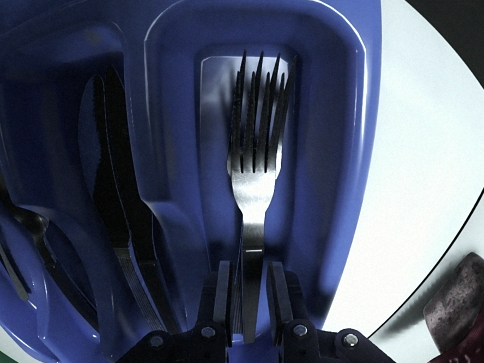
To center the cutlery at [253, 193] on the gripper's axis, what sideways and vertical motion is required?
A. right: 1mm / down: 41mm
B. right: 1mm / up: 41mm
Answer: B
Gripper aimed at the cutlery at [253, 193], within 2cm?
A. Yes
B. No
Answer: B
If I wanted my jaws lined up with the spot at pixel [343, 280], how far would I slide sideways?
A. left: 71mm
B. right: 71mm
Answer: B
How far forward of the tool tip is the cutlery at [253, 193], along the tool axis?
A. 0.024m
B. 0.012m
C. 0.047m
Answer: B
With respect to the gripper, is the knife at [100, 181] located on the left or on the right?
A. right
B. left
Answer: B
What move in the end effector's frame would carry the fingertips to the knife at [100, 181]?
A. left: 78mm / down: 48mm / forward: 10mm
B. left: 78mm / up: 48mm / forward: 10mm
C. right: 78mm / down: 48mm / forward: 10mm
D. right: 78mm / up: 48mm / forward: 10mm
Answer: B
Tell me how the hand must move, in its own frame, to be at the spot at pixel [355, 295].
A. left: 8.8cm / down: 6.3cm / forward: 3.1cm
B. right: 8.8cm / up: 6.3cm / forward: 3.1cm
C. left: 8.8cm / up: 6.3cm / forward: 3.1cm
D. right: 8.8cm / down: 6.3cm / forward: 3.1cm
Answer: D
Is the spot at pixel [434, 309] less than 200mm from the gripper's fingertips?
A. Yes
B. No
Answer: B
